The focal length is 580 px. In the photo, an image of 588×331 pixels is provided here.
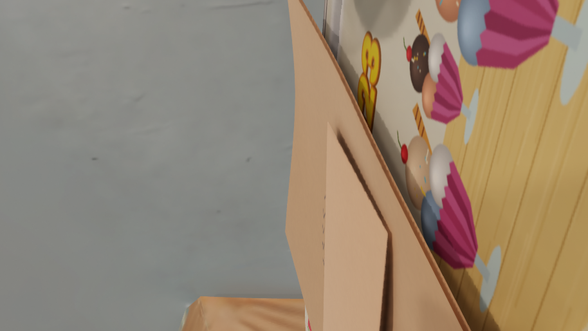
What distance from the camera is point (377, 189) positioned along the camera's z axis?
0.302 meters

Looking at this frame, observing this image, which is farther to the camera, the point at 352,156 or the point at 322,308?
the point at 322,308

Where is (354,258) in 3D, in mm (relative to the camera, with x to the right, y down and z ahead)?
(37, 57, 355)

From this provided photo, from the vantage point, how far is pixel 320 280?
1.736 ft

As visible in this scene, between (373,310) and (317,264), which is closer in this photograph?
(373,310)

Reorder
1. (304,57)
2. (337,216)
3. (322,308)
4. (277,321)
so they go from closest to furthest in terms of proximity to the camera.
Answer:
(337,216)
(304,57)
(322,308)
(277,321)

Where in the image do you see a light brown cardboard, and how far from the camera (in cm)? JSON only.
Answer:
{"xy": [362, 266], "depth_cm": 33.8}

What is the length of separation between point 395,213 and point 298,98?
1.009 ft

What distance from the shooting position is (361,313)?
1.154 ft

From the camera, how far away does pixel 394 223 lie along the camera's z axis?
0.277 m

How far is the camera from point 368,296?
32.9 cm

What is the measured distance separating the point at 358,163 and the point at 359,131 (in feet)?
0.102

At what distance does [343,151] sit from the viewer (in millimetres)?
360

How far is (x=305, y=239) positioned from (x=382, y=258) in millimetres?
293

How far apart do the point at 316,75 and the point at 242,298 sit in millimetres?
399

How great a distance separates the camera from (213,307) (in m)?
0.746

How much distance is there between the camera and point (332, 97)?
399 mm

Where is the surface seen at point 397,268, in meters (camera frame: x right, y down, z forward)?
(0.051, 0.051, 0.287)
